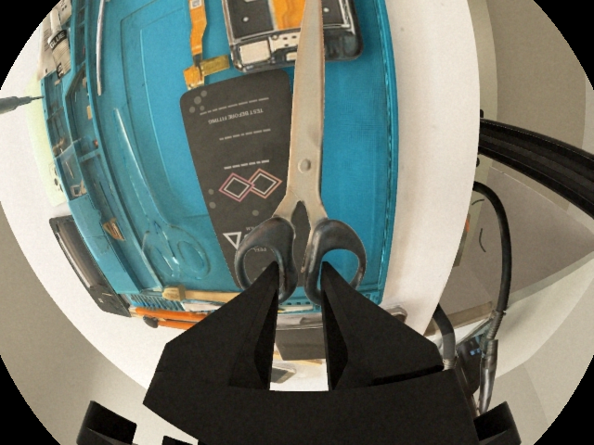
Q: Which object, the orange flex cable located at (198, 72) or the wooden brush located at (171, 293), has more distance to the camera?
A: The wooden brush, I'd say.
Q: How far off is the black handled scissors located at (306, 134) from whoever took this picture? Use cm.
A: The depth is 8.0 centimetres.
Q: Say the depth of the blue silicone mat located at (143, 245). Use cm.
A: It's about 17.4 centimetres away.
